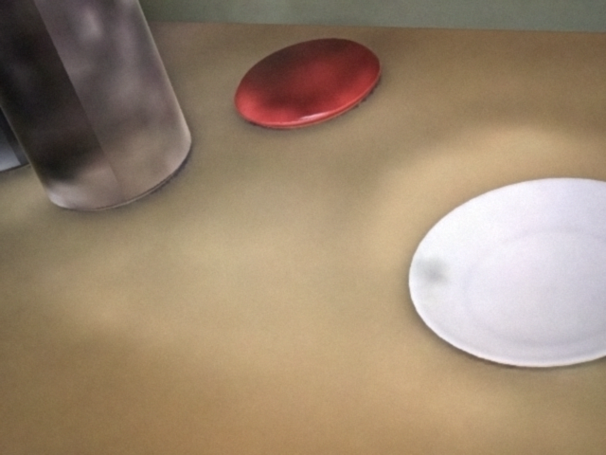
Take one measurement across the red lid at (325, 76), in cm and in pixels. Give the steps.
Actual size ~ 7.5 cm
Edges: (235, 107), (378, 59)
Apparent size = sqrt((378 - 235)**2 + (107 - 59)**2) = 151 px
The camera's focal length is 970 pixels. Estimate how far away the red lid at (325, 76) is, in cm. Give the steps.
Distance from the camera = focal length * actual size / apparent size = 970 * 7.5 / 151 = 48.2 cm
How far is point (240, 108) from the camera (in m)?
0.482
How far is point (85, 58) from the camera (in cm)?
40.7
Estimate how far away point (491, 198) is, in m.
0.366
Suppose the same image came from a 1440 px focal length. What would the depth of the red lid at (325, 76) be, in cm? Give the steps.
Distance from the camera = focal length * actual size / apparent size = 1440 * 7.5 / 151 = 71.5 cm
